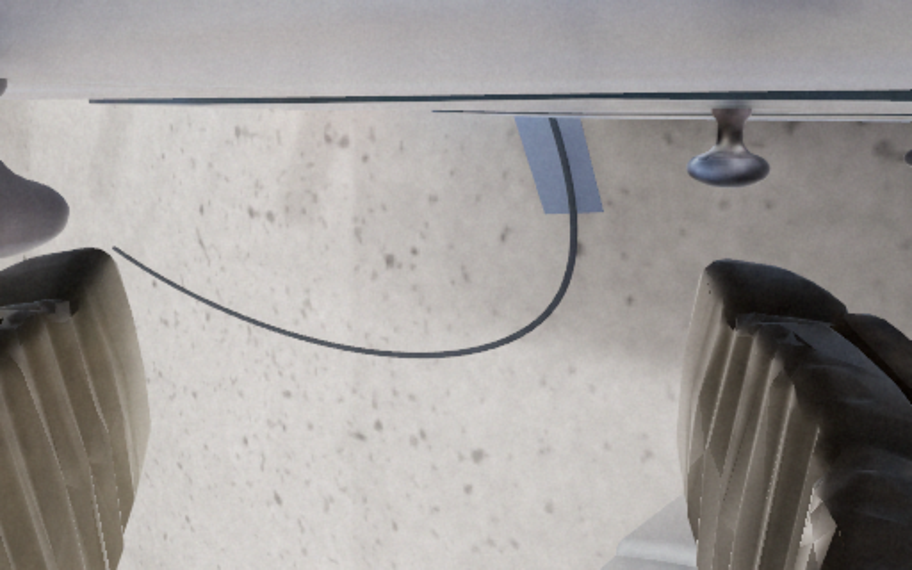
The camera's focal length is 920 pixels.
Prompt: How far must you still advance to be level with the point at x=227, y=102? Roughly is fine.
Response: It's 28 centimeters.

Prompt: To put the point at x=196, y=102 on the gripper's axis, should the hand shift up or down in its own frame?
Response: Shift down.

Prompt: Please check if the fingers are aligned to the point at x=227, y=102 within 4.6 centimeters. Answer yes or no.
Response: No

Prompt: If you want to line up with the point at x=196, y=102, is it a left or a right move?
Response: Left for the point at x=196, y=102.

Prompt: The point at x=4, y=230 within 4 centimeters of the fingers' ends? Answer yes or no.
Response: No

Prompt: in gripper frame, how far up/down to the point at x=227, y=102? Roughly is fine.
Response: Shift 6 centimeters down.

